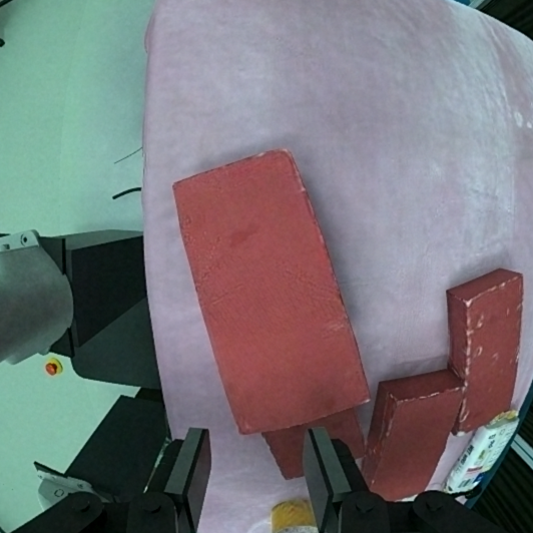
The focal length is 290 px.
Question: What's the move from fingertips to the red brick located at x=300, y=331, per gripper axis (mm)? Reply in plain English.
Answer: 35 mm right, 9 mm up and 135 mm forward from the fingertips.

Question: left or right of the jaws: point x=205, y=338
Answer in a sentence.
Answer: The answer is left.

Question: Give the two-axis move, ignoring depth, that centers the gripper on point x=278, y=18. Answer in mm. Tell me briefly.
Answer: Roughly 28 mm right and 365 mm up.

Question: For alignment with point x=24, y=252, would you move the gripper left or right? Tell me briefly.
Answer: Left, as far as I can tell.

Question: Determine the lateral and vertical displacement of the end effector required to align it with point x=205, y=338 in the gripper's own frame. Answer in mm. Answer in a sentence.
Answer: In the tool frame, pointing the fingers straight at point x=205, y=338 calls for a shift of 60 mm left and 34 mm down.

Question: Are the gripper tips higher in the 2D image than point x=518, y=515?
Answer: Yes.

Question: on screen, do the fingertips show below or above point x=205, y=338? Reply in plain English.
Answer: The fingertips appear below point x=205, y=338 in the photo.

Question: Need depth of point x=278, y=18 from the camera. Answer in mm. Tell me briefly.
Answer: 281 mm, roughly.

